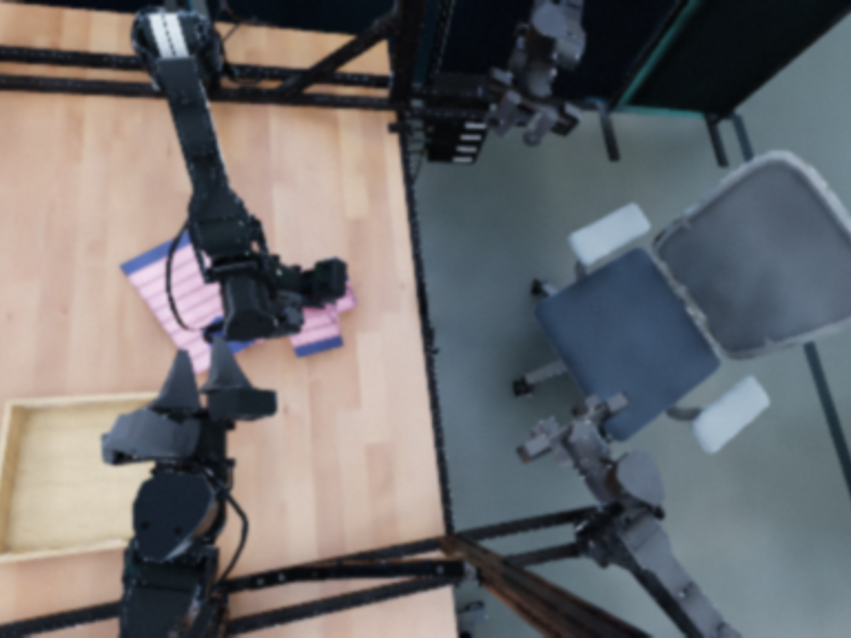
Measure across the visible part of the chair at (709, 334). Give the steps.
True size ≈ 68.2 cm
Edge pixels: (608, 215), (768, 404)
Size in the image = √((768 − 608)² + (404 − 215)²) = 248 px
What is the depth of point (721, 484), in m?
2.066
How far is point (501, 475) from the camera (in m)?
1.835
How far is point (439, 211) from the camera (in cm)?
207.6
